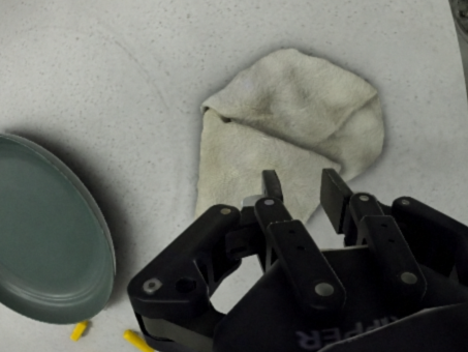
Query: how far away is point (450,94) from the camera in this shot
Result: Roughly 0.258 metres.
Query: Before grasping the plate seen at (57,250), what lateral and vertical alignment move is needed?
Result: Left: 0.240 metres and down: 0.125 metres.
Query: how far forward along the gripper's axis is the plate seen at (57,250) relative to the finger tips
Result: Roughly 0.093 metres.
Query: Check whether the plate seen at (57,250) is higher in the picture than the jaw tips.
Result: Nope.
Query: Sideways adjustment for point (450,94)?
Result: Right: 0.190 metres.
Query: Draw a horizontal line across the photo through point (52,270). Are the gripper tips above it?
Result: Yep.
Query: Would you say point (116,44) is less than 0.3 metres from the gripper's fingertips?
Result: Yep.
